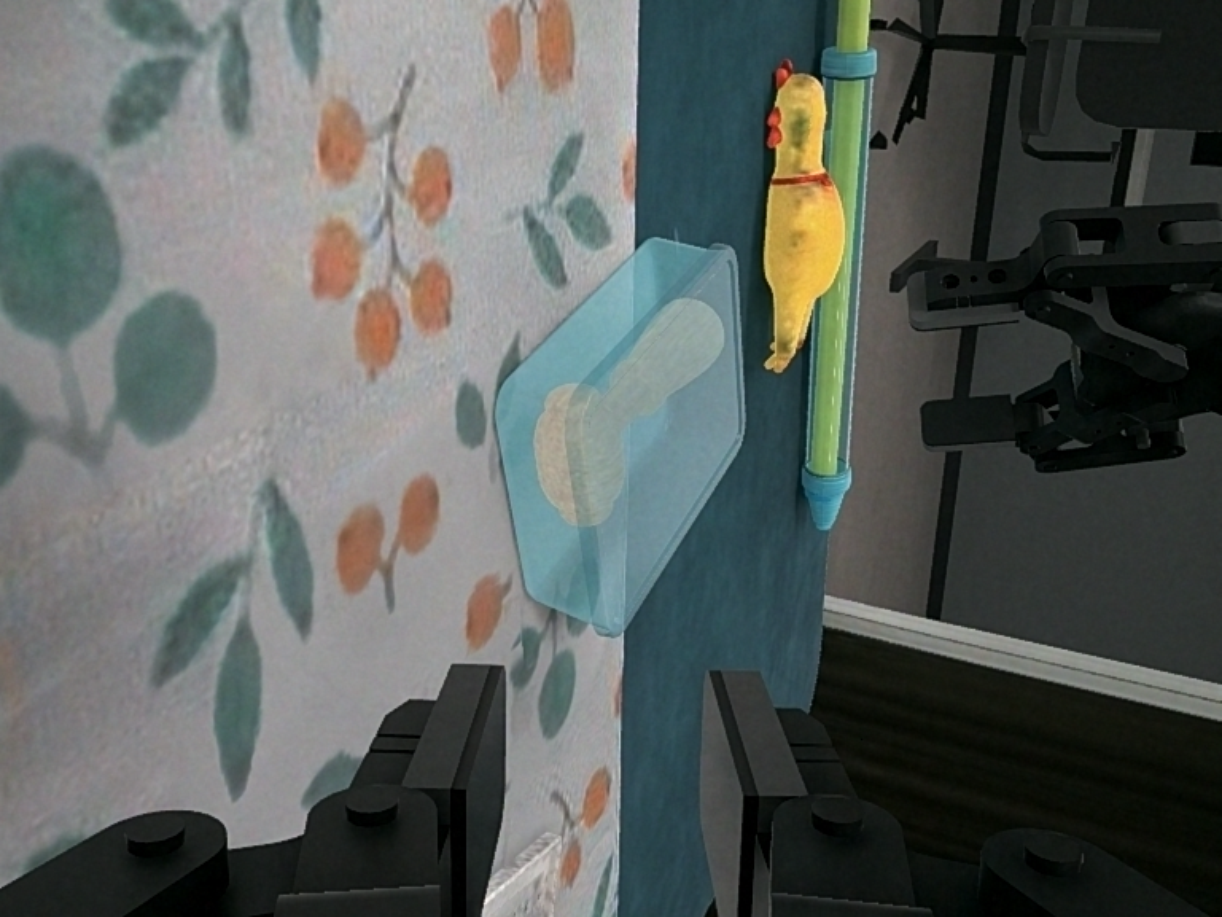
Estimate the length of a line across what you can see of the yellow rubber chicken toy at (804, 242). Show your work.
Real size ≈ 14.3 cm
Opposite edges: (801, 346), (809, 74)
Apparent size = √((809 − 801)² + (346 − 74)²) = 272 px
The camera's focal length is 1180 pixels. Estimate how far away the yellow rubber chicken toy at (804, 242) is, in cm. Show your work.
Distance from the camera = focal length × real size ÷ apparent size = 1180 × 14.3 ÷ 272 = 62.0 cm
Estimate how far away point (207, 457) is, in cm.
27.6
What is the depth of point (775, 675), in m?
0.813
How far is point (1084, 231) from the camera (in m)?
0.400
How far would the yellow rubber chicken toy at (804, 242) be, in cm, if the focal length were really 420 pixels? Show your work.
Distance from the camera = focal length × real size ÷ apparent size = 420 × 14.3 ÷ 272 = 22.1 cm
